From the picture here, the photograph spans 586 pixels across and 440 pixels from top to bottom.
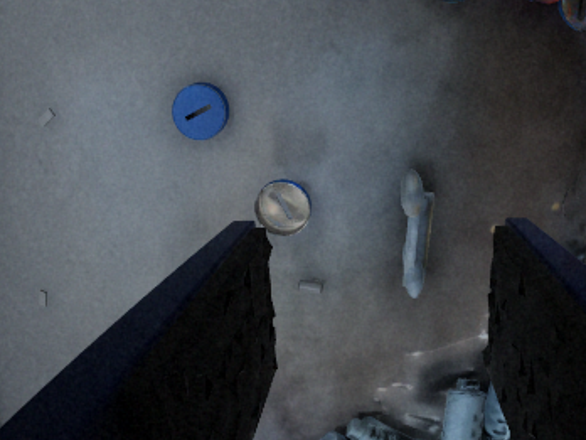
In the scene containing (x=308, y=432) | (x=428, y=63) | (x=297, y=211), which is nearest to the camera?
(x=428, y=63)

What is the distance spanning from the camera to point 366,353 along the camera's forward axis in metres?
0.192

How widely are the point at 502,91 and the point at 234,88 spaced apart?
0.264 feet

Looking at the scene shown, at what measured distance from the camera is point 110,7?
0.164 meters

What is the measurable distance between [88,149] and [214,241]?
0.122m

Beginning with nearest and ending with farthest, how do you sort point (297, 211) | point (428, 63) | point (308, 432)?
point (428, 63) < point (297, 211) < point (308, 432)

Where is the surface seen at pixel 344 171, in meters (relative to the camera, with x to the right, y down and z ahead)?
(0.016, -0.015, 0.171)

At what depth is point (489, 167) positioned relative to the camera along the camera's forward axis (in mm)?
163

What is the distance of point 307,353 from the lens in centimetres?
19.6

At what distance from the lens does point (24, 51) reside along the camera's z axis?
0.173m

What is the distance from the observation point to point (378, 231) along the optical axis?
17.6 cm

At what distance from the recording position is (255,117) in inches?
6.66

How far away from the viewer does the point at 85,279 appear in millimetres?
199

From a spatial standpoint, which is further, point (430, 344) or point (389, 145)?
point (430, 344)

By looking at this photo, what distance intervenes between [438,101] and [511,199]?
39mm

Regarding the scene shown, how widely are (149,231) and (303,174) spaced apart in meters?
0.058

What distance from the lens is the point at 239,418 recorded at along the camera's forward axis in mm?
65

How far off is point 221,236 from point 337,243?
0.102 metres

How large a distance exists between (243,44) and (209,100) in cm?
1.9

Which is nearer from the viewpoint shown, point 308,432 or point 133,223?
point 133,223

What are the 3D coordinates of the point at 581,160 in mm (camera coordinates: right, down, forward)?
(90, -19, 158)

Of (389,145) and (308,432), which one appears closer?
(389,145)

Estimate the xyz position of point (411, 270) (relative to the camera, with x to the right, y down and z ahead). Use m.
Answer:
(0.035, 0.015, 0.164)
